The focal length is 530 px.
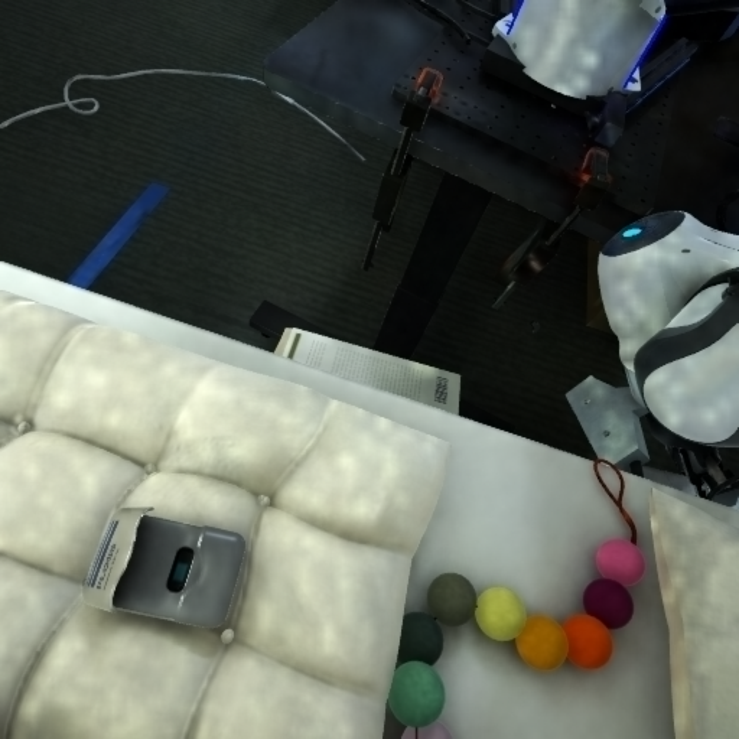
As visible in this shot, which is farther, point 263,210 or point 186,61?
point 186,61

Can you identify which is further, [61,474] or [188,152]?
[188,152]

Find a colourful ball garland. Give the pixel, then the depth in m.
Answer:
[420,632], 0.279 m

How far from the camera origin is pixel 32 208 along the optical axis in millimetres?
1320

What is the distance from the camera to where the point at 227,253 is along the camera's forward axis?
137.7cm

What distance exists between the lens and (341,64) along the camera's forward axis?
59.2 centimetres

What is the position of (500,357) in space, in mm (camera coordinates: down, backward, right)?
(-32, -1391, 344)

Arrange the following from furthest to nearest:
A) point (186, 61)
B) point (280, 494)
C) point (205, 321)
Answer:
point (186, 61) > point (205, 321) > point (280, 494)

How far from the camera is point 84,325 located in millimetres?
299

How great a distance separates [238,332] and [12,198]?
2.223ft

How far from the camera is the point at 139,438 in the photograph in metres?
0.268

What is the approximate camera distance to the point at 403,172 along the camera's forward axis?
580mm

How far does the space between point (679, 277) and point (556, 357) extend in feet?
3.386

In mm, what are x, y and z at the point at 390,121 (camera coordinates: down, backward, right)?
(-260, -555, 22)

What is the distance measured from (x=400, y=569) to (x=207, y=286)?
1.158m

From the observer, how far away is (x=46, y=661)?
0.216 meters

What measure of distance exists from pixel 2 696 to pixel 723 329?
415 mm

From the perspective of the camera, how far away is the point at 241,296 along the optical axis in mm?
1316
